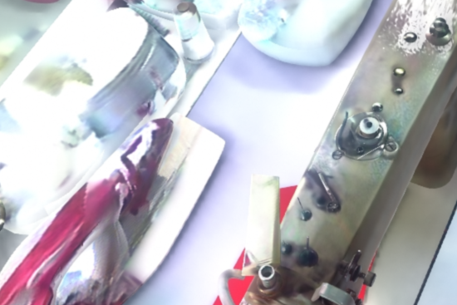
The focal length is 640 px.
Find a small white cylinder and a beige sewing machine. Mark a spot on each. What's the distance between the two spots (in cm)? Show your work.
Small white cylinder: at (199, 39), depth ≈ 111.4 cm
Beige sewing machine: at (349, 172), depth ≈ 67.8 cm
Difference across the image ≈ 31.8 cm
Depth difference = 111.4 - 67.8 = 43.6 cm
Distance = √(difference across the image² + depth difference²) = √(31.8² + 43.6²) = 54.0 cm
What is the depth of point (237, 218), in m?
0.943
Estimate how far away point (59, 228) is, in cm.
88.0
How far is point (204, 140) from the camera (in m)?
0.982
